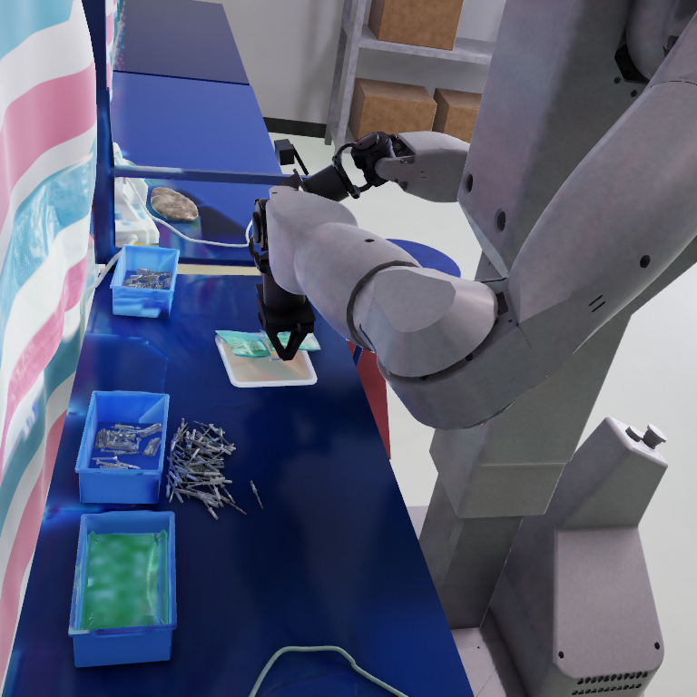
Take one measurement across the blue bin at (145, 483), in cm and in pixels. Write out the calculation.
Actual size ≈ 9.4 cm
Edge pixels: (80, 444), (164, 451)
Size in the image = √((164 − 80)² + (451 − 444)²) = 84 px
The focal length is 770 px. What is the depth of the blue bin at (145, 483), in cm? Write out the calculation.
Depth = focal length × actual size ÷ size in the image = 770 × 9.4 ÷ 84 = 86.2 cm
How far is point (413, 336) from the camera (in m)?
0.59
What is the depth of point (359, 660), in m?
0.77
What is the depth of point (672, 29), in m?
0.75
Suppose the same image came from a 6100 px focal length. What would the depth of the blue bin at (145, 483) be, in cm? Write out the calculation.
Depth = focal length × actual size ÷ size in the image = 6100 × 9.4 ÷ 84 = 682.6 cm
